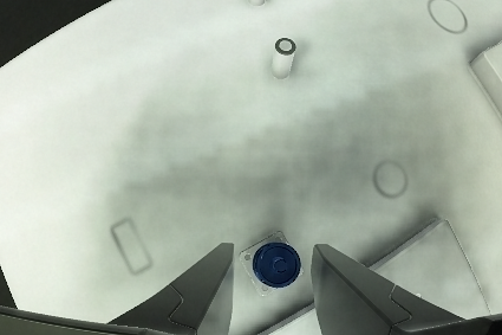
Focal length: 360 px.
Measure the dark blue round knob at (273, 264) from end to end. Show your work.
Actual size: about 1.4 cm
Edges: (253, 264), (300, 264)
Size in pixels = 300 - 253 = 47 px
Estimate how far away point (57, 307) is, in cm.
12.2
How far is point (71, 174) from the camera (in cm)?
13.3
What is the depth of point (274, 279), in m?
0.10
